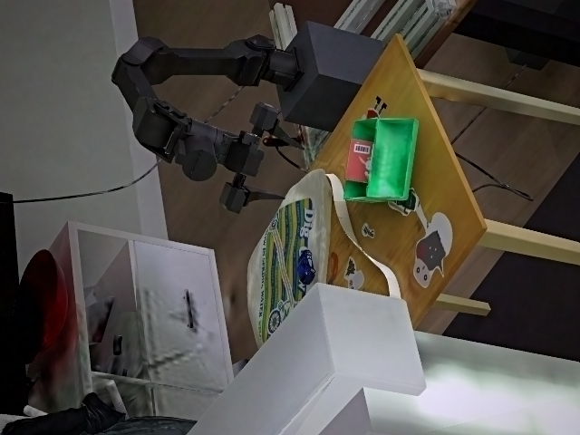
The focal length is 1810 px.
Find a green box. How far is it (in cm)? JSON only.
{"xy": [382, 135], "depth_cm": 304.7}
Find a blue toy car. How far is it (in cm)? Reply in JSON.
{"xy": [305, 274], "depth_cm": 323.8}
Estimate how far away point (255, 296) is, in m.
3.439
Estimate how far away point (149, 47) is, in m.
3.159
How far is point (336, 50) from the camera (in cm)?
346.4
